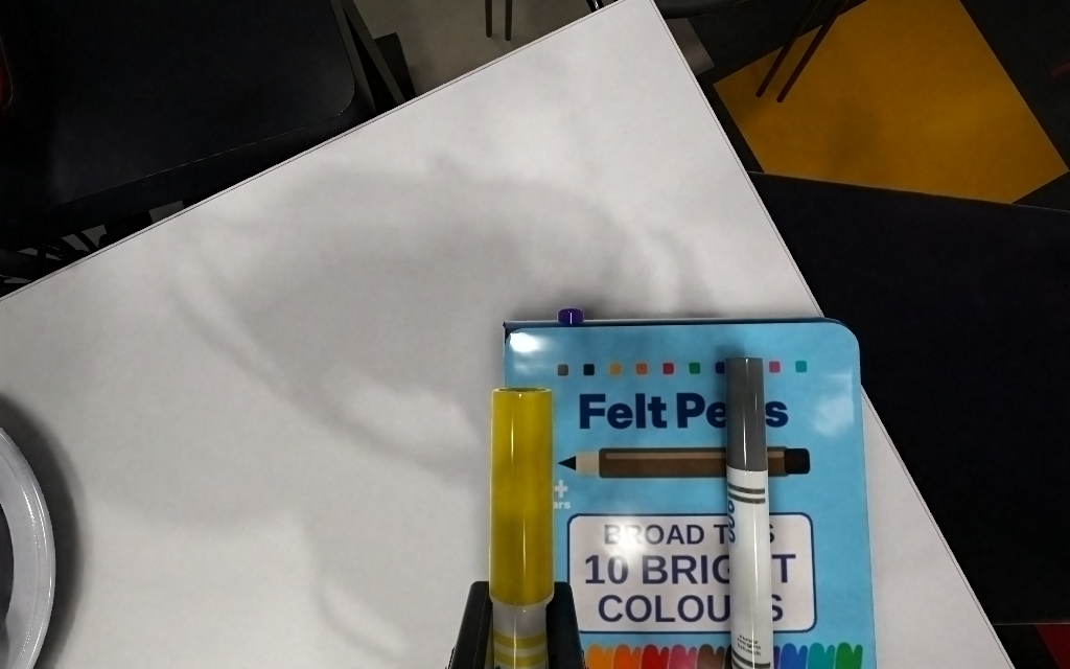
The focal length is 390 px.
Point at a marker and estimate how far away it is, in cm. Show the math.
Pixel: (514, 636)
Edges: (493, 629), (545, 629)
Size in the image = 545 - 493 = 52 px
True size ≈ 1.1 cm
Depth = focal length * true size / size in the image = 390 * 1.1 / 52 = 8.3 cm
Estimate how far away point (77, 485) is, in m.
0.194
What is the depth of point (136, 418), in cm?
19.5
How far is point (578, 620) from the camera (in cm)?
16.8
